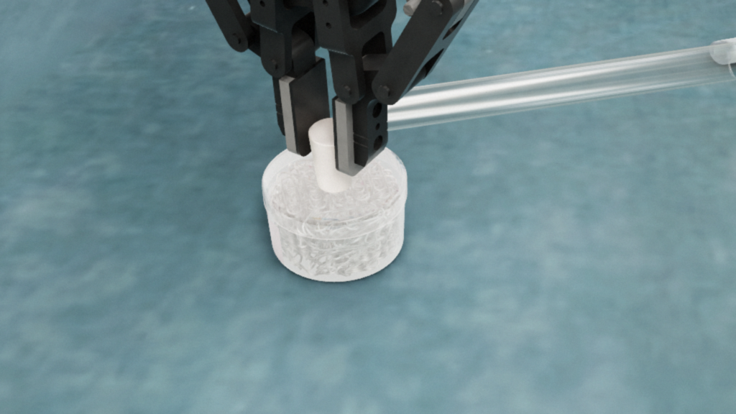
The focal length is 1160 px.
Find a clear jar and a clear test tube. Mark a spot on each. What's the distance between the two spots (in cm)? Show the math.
Clear jar: at (313, 254), depth: about 48.8 cm
Clear test tube: at (697, 62), depth: about 59.2 cm
Difference across the image: about 21.2 cm
Depth difference = 59.2 - 48.8 = 10.4 cm
Total distance = sqrt(difference across the image^2 + depth difference^2) = sqrt(21.2^2 + 10.4^2) = 23.6 cm
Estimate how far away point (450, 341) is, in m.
0.47
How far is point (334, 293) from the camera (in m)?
0.49
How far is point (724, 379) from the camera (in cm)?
44.9
